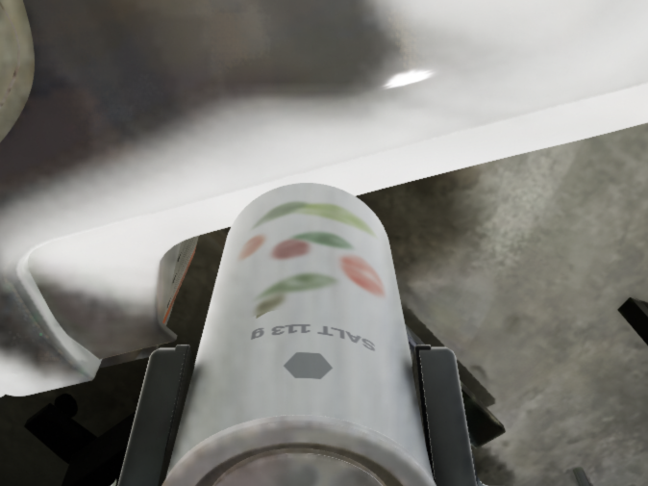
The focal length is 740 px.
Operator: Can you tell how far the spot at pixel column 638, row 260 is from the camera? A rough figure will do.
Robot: 138 cm
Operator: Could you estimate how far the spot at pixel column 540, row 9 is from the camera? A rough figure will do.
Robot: 26 cm
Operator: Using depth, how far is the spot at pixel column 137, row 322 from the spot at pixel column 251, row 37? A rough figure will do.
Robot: 21 cm
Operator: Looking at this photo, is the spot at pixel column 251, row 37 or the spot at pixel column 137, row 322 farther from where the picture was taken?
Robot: the spot at pixel column 137, row 322
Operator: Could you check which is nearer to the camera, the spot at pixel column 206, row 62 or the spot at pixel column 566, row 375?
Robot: the spot at pixel column 206, row 62
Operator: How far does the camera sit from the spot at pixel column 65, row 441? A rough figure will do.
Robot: 142 cm
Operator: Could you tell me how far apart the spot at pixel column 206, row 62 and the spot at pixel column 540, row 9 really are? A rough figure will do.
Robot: 12 cm
